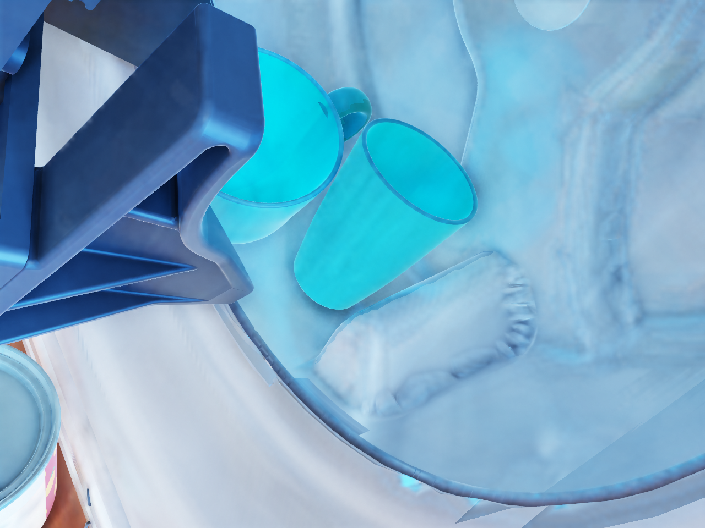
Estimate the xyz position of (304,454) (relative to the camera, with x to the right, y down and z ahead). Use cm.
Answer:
(-1.2, 4.9, 17.2)

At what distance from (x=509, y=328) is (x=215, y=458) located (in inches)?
3.72

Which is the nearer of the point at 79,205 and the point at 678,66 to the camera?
the point at 79,205

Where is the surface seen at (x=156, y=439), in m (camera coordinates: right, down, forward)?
(-0.056, 0.051, 0.193)

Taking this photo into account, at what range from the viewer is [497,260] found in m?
0.207

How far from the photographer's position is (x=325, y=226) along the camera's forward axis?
0.194m

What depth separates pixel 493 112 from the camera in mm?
200

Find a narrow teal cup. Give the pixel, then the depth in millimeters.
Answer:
[414, 194], 211 millimeters

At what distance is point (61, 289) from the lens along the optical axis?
0.143 metres

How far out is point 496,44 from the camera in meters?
0.194

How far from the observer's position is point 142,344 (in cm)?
21.4

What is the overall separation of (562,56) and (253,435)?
13.2 centimetres

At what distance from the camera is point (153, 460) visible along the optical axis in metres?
0.189

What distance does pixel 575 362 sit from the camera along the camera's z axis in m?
0.189

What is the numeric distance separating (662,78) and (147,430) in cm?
16.9

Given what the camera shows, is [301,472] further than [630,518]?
Yes

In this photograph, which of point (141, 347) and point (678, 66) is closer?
point (678, 66)

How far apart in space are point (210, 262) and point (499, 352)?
3.57 inches
